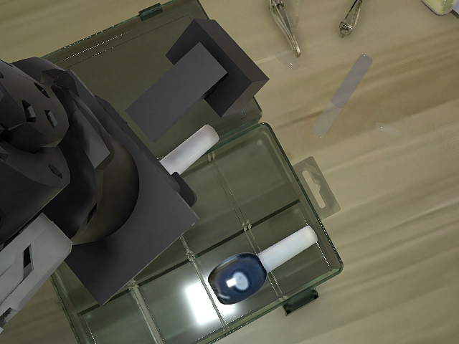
Quick one: is the navy nail polish bottle at pixel (223, 279) under 20 millimeters wide? Yes or no?
no
How far into the scene is the navy nail polish bottle at pixel (223, 279), counting from the camera, in mm? Tell me briefly.
About 413 millimeters.
Estimate, in the real 3D scene, the distance from the translucent nail file at pixel (359, 68) to the navy nail polish bottle at pixel (223, 279). Measure in mm. Tell me briefly.
Just about 213 millimeters.
